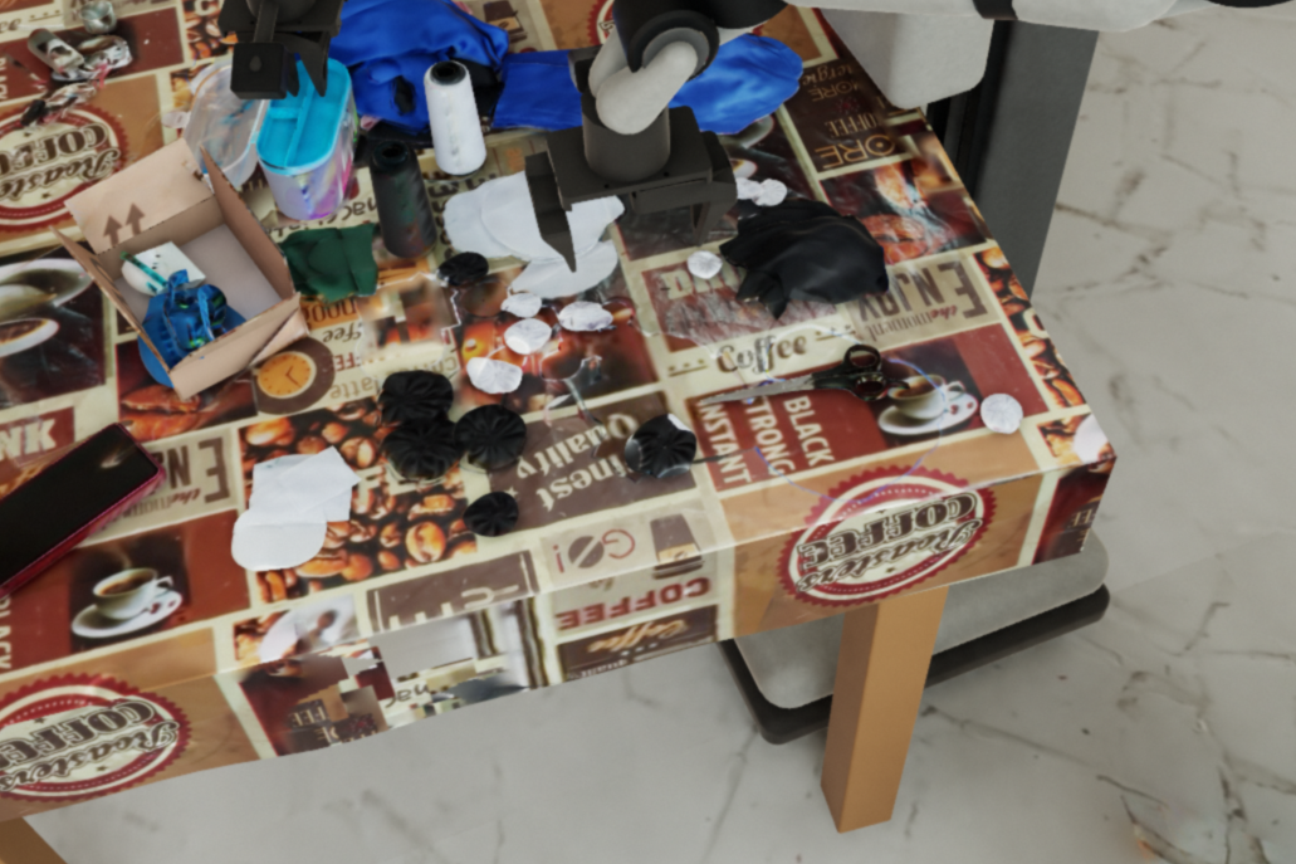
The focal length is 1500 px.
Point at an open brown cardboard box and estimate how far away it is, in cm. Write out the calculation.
Pixel: (133, 206)
Opposite edges: (115, 173), (257, 361)
Span in the image = √((257 − 115)² + (361 − 173)²) = 236 px
True span ≈ 20.2 cm
Depth = focal length × true span ÷ span in the image = 1500 × 20.2 ÷ 236 = 128.4 cm
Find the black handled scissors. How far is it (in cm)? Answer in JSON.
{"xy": [816, 380], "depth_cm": 117.8}
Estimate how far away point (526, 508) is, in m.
1.138
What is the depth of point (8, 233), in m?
1.360
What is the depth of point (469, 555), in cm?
111.7
